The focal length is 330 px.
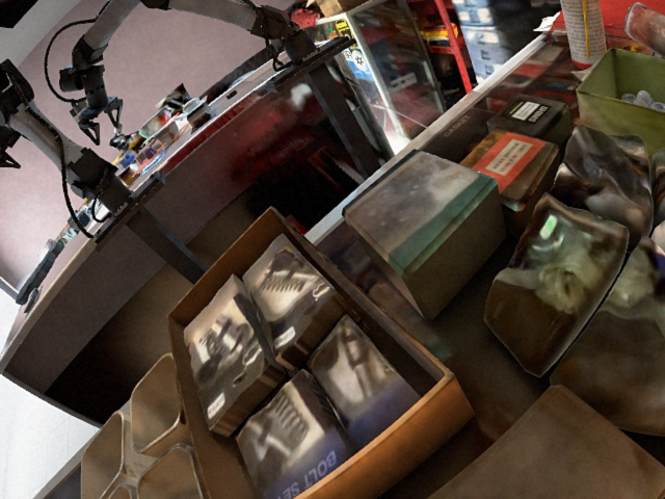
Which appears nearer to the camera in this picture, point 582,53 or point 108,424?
point 108,424

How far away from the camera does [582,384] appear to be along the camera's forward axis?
119mm

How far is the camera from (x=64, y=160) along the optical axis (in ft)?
1.61

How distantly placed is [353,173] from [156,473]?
3.061ft

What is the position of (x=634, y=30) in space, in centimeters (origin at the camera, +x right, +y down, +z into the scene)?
(33.5, -24.2, 20.1)

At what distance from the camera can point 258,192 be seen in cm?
89.5

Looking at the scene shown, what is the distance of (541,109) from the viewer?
260 millimetres

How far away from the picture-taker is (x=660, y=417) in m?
0.09

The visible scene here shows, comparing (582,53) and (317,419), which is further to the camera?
(582,53)

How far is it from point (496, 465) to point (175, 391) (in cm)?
26.3

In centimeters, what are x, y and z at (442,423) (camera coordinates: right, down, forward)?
(5.5, 8.8, 14.6)

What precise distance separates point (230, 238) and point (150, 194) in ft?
1.14

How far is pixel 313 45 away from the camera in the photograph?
1.989 feet

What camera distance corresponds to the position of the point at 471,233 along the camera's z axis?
208mm

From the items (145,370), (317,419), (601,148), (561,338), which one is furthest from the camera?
(145,370)

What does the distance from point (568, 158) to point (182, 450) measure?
350mm

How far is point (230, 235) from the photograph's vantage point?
915 millimetres

